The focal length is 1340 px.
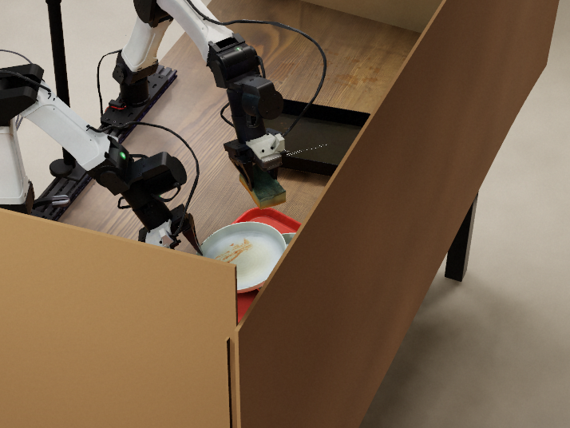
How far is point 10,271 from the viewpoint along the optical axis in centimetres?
162.0

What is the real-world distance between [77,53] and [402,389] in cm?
169.0

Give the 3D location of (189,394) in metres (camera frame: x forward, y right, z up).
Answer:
(1.683, -0.119, -0.226)

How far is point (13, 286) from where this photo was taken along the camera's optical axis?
1639mm

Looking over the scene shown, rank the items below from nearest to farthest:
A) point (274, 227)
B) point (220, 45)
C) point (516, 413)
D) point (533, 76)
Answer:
point (220, 45), point (274, 227), point (533, 76), point (516, 413)

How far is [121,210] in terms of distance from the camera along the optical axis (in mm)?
2782

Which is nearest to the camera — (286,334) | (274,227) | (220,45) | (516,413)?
(286,334)

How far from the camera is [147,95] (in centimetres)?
297.2

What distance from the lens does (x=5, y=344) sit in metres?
1.734

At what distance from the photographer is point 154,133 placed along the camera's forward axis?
2.958 m

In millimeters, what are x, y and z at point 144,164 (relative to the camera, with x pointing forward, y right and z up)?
(2500, -261, 91)

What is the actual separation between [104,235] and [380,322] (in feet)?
2.925

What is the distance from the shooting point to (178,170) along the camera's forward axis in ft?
8.231

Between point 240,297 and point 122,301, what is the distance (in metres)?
1.021

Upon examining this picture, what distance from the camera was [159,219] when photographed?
2.545 metres

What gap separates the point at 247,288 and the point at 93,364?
2.878 feet

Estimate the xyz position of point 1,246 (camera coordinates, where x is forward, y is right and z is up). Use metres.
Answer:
(1.592, -0.335, -0.038)

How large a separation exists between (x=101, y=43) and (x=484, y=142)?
198.7 cm

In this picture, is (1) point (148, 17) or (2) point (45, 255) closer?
(2) point (45, 255)

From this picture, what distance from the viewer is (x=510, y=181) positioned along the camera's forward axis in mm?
3955

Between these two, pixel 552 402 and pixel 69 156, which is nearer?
pixel 69 156

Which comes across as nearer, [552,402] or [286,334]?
[286,334]

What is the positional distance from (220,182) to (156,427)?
3.741 feet
